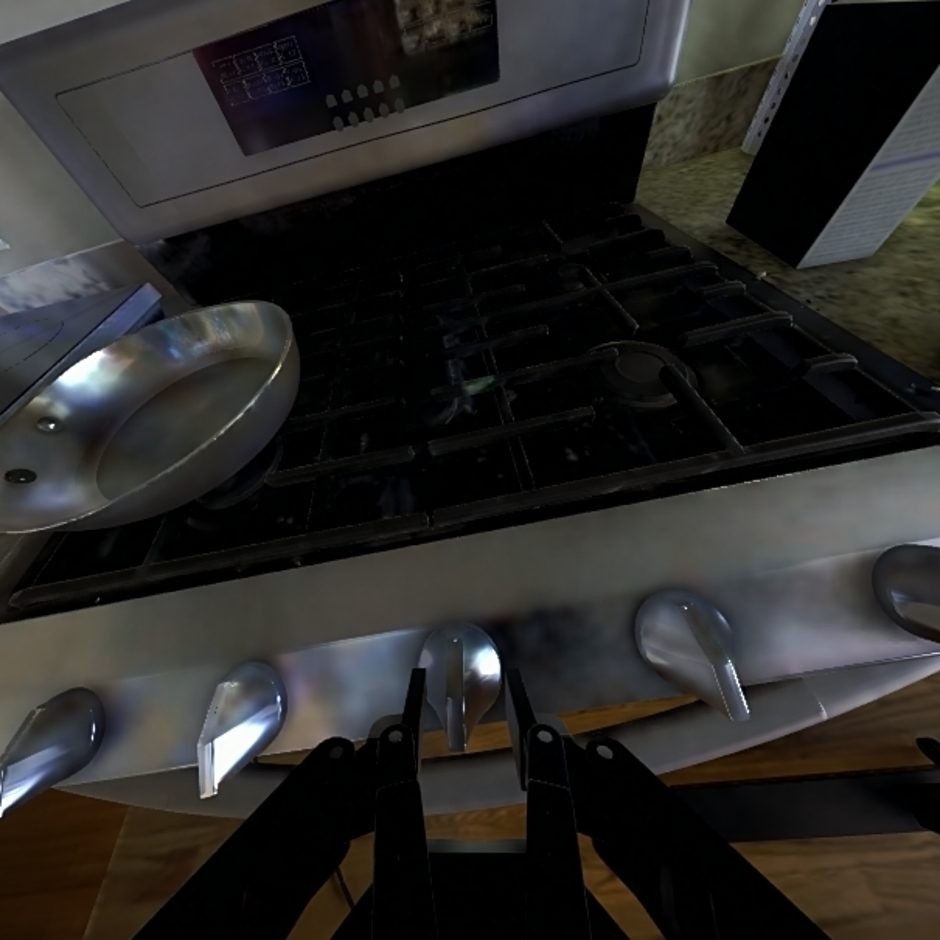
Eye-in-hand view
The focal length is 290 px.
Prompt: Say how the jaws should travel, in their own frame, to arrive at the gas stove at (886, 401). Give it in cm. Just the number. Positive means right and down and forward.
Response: [+30.0, -15.9, +3.8]

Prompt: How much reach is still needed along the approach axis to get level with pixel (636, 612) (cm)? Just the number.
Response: 1.5

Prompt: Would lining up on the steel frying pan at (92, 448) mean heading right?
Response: no

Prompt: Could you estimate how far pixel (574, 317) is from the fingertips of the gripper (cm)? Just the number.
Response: 38.6

